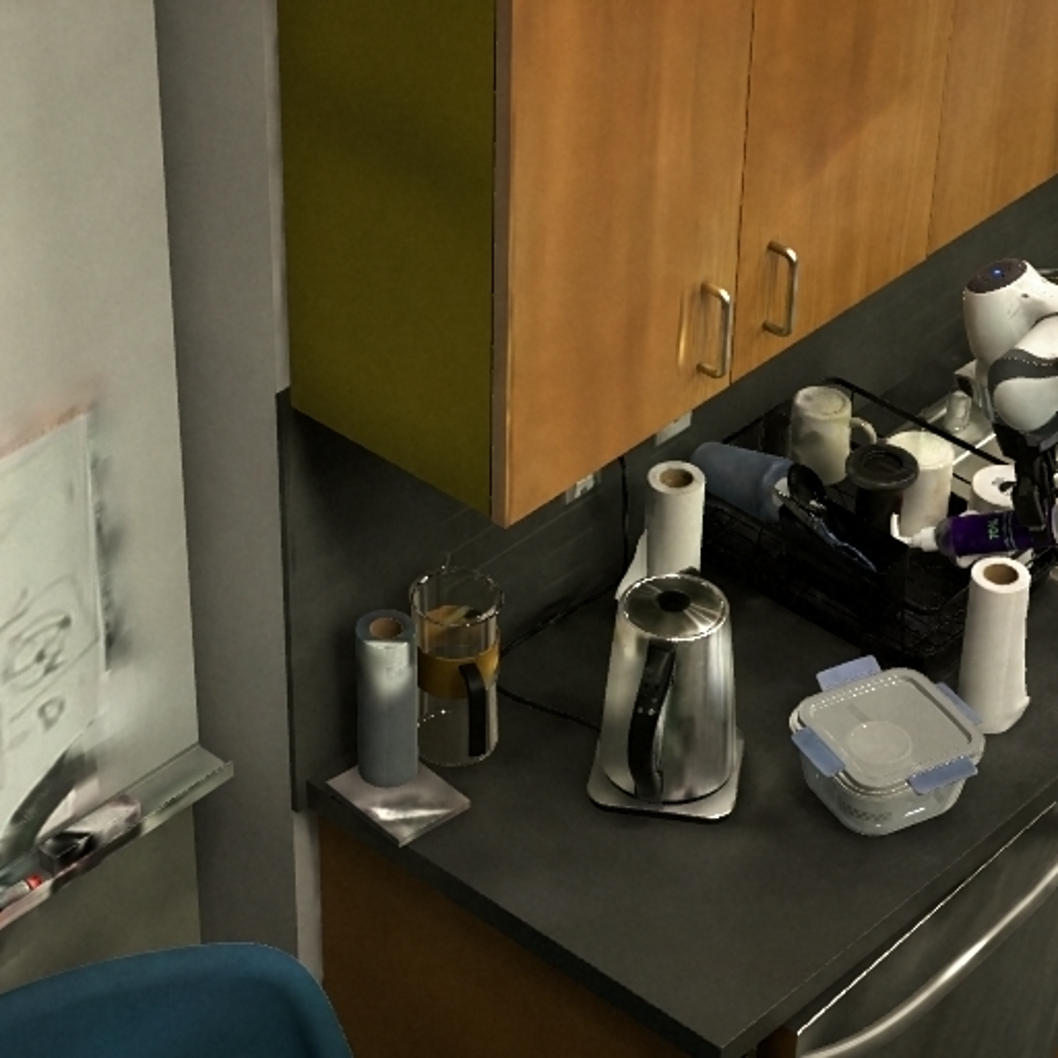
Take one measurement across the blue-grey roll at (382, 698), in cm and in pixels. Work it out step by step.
Real size: about 6.4 cm
Edges: (358, 698), (416, 698)
Size in pixels = 416 - 358 = 58 px
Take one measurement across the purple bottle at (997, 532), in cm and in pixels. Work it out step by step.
Real size: about 4.5 cm
Edges: (995, 512), (999, 551)
Size in pixels = sqrt((999 - 995)^2 + (551 - 512)^2) = 39 px
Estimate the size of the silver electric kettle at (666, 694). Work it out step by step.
Real size: about 25.7 cm
Edges: (662, 574), (670, 805)
Size in pixels = sqrt((670 - 662)^2 + (805 - 574)^2) = 231 px
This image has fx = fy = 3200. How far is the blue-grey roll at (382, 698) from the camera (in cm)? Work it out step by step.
Distance = focal length * real size / size in pixels = 3200 * 6.4 / 58 = 353.1 cm
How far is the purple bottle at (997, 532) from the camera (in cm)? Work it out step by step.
Distance = focal length * real size / size in pixels = 3200 * 4.5 / 39 = 369.2 cm
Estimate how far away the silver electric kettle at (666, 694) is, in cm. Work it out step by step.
Distance = focal length * real size / size in pixels = 3200 * 25.7 / 231 = 356.0 cm
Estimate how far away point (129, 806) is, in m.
3.53
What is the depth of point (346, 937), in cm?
370.5
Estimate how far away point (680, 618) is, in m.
3.43
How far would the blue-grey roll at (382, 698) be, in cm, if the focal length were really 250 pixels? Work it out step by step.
Distance = focal length * real size / size in pixels = 250 * 6.4 / 58 = 27.6 cm
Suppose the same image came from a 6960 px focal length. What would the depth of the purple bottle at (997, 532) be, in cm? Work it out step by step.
Distance = focal length * real size / size in pixels = 6960 * 4.5 / 39 = 803.1 cm
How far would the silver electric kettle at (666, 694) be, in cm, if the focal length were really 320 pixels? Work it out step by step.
Distance = focal length * real size / size in pixels = 320 * 25.7 / 231 = 35.6 cm
